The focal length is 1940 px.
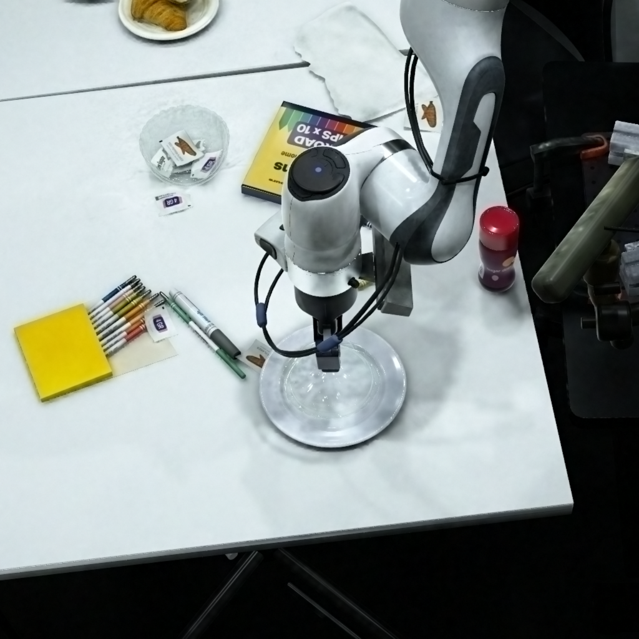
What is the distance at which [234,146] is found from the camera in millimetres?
2699

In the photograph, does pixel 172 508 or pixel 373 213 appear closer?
pixel 373 213

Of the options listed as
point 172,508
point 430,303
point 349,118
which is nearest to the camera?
point 172,508

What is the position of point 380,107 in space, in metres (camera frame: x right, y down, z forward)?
(0.086, -0.297, 2.716)

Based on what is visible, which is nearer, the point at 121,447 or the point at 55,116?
the point at 121,447

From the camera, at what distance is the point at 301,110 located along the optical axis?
2710mm

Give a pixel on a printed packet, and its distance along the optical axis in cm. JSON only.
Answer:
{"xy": [160, 325], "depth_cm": 251.9}

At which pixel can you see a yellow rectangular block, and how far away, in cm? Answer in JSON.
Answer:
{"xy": [70, 351], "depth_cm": 249.4}

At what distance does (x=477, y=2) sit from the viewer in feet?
6.601

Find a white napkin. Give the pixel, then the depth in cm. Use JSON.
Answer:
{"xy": [376, 80], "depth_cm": 275.2}

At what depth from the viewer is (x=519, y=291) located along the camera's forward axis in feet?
8.307

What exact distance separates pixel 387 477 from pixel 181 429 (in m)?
0.267

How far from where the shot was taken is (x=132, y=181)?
267.0cm

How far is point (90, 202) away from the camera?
8.697 ft

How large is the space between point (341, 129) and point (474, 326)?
0.370m

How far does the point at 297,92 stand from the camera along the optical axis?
2753 mm

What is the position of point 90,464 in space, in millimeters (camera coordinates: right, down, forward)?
(-284, 180, 2404)

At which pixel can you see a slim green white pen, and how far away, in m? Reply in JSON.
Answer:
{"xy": [215, 347], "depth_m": 2.491}

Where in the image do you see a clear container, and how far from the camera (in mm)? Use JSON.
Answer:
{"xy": [193, 117], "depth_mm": 2682}

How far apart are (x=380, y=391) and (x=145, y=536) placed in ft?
1.148

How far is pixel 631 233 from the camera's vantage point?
100.54 inches

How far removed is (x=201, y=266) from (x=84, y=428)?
286 millimetres
